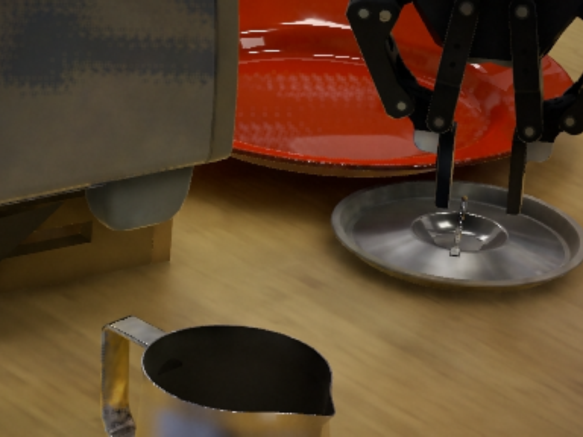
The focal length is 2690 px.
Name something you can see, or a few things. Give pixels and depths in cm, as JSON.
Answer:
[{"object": "silver pot lid", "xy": [497, 263], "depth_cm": 124.1}]

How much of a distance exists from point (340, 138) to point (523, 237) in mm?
144

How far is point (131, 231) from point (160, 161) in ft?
0.230

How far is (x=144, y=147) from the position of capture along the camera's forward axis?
3.729ft

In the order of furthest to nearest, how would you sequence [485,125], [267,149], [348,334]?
[485,125], [267,149], [348,334]

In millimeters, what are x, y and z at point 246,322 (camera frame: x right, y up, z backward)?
(-20, -45, -1173)

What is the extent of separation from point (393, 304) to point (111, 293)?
0.414 ft

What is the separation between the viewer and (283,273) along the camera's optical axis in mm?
1223

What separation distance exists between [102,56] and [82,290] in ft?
0.428

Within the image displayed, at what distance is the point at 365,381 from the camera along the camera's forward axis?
1131 mm

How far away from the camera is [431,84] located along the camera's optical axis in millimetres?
1461

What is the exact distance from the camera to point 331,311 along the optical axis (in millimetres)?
1190

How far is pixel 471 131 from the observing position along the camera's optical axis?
1402mm

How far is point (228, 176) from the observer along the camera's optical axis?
1322 mm

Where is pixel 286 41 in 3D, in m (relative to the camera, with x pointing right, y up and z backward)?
(-0.003, 0.098, -1.486)

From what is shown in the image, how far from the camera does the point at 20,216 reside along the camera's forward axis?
1140mm

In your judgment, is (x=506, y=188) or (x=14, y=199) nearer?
(x=14, y=199)

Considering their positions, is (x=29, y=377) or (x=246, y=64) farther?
(x=246, y=64)
